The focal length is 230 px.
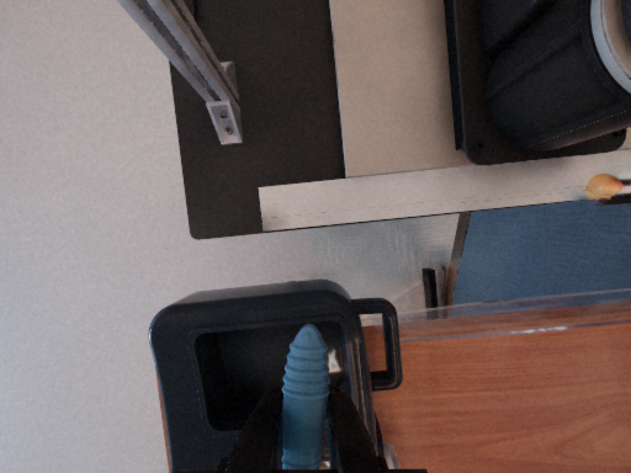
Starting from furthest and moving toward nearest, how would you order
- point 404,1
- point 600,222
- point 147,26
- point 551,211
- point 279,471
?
point 551,211 → point 600,222 → point 404,1 → point 147,26 → point 279,471

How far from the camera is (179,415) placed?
0.556 ft

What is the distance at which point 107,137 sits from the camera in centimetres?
88.0

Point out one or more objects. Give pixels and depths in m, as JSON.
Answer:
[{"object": "blue-handled spoon", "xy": [300, 382], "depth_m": 0.115}]

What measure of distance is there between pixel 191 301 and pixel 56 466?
1504mm

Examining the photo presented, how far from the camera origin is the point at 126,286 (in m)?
0.90

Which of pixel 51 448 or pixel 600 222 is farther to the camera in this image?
pixel 51 448

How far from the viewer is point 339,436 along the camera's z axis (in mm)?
97

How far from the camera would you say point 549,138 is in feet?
0.50

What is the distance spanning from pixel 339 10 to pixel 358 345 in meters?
0.27

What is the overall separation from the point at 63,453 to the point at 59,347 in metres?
0.44

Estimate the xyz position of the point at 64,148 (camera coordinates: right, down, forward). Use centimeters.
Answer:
(-96.0, -33.7, 88.2)

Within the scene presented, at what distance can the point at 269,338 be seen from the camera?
198 millimetres

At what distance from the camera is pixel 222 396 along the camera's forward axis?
7.54 inches

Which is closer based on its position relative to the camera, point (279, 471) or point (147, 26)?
point (279, 471)

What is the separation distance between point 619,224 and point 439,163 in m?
0.37

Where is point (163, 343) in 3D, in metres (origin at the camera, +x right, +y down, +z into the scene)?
(-0.111, 0.077, 0.167)

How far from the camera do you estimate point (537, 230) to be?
46.8 cm
